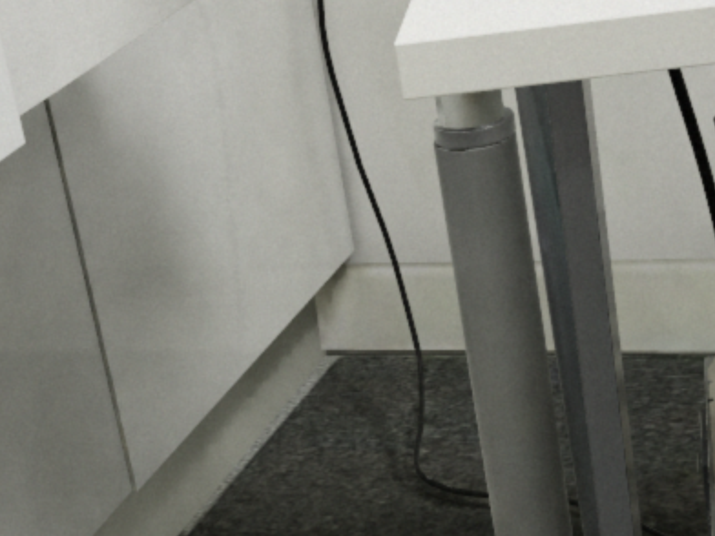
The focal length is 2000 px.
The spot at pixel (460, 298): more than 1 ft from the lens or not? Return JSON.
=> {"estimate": true}
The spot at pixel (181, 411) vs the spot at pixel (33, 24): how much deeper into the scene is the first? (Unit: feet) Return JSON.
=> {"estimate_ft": 2.8}
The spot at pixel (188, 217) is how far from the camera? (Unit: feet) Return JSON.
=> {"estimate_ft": 6.5}
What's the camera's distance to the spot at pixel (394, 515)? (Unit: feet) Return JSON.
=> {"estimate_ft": 6.7}
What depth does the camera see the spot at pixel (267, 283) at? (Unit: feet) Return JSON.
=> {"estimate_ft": 7.0}
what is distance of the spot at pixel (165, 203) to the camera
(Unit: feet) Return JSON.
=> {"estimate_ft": 6.3}
